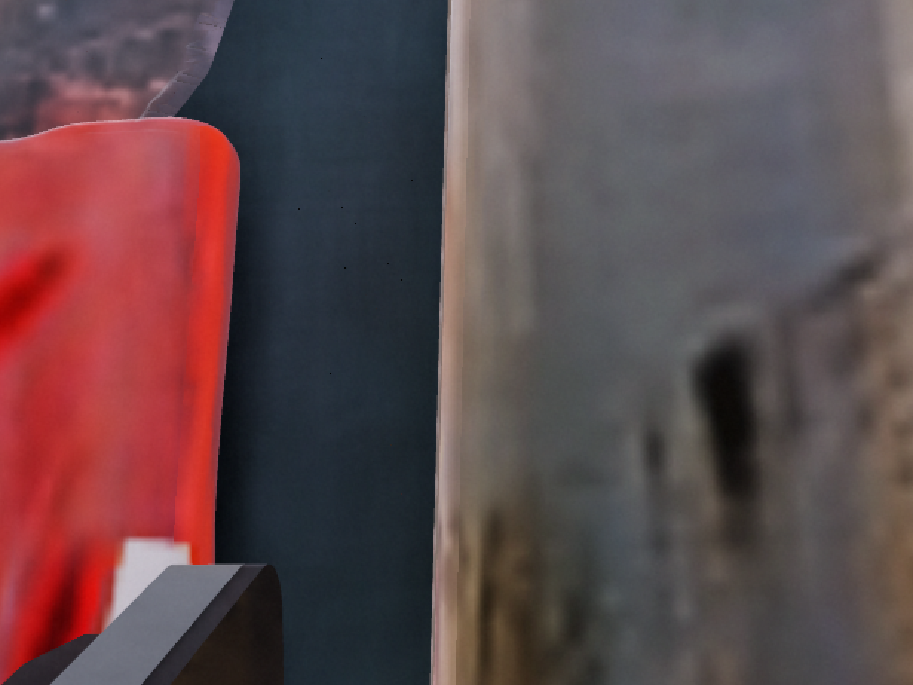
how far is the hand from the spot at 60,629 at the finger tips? Around 9.3 cm
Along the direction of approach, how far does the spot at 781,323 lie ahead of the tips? Around 2.4 cm
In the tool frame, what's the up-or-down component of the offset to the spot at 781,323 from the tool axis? 2.3 cm up
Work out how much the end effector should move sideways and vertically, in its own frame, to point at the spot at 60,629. 7.7 cm left; 1.6 cm down
